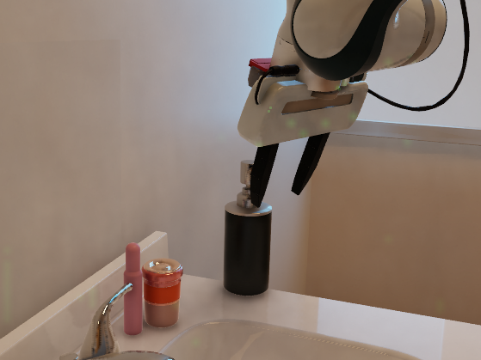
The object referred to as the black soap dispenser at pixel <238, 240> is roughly 12.1 cm long.
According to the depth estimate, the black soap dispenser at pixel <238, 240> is 80.3 cm from the camera.
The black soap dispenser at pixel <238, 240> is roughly 6.3 cm across.
